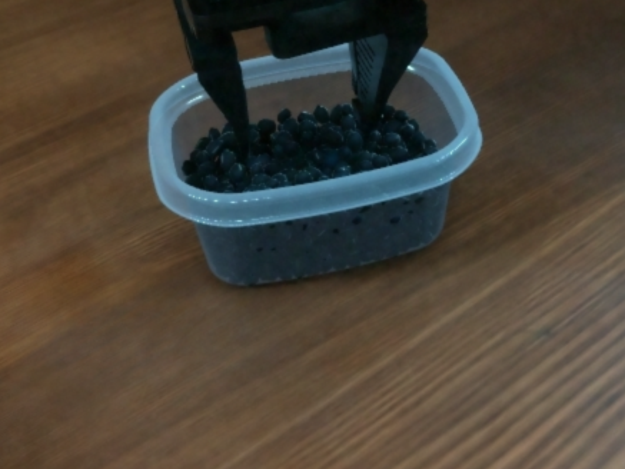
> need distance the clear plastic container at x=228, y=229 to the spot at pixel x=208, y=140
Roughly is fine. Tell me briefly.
Best guess: 3 in.
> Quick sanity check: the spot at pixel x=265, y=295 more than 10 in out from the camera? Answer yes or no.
yes
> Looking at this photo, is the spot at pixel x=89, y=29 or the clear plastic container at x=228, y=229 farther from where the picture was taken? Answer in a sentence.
That's the spot at pixel x=89, y=29.
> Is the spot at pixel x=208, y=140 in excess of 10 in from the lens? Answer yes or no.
yes
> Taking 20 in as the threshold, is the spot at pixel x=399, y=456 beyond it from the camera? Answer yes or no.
no
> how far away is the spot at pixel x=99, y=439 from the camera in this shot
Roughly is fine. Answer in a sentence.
It's roughly 17 in from the lens.
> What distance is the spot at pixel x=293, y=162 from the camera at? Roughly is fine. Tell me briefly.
Roughly 20 in.
